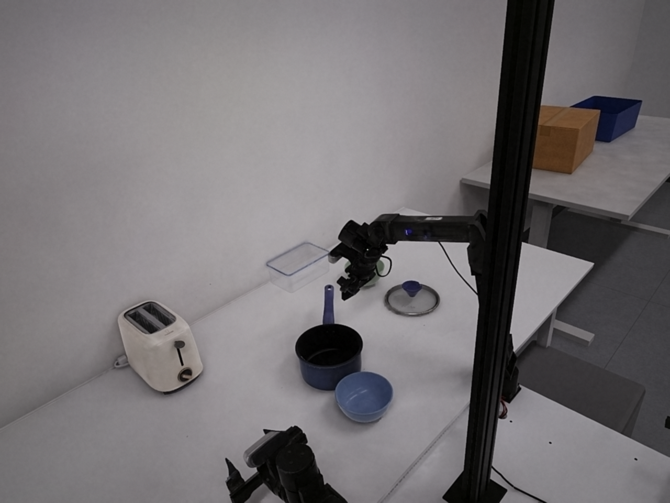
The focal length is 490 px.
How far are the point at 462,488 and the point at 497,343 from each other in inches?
14.32

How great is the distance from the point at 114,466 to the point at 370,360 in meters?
0.649

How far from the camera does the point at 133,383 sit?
1.285 m

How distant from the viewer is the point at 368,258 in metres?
1.221

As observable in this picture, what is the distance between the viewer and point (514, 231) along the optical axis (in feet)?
2.247

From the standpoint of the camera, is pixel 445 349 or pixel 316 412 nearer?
pixel 316 412

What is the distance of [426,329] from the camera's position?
4.591 feet

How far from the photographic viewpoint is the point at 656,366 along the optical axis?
2.239 metres

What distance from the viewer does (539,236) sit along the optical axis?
7.665ft

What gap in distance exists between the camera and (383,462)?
1.026m

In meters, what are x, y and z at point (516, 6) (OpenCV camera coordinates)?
(0.204, -0.274, 0.547)

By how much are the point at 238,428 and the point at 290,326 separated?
383 mm

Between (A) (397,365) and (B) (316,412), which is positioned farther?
(A) (397,365)

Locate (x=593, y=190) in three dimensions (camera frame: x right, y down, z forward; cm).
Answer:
(115.3, -27.0, 217.9)

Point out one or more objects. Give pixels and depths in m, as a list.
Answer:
- blue saucepan (333, 351): 1.337 m
- white toaster (145, 323): 1.288 m
- clear plastic container (313, 260): 1.631 m
- blue bowl (366, 392): 1.186 m
- glass pot lid (423, 299): 1.493 m

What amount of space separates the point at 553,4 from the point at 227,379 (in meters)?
1.082

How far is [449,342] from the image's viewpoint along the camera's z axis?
52.96 inches

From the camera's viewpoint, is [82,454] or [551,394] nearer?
[82,454]
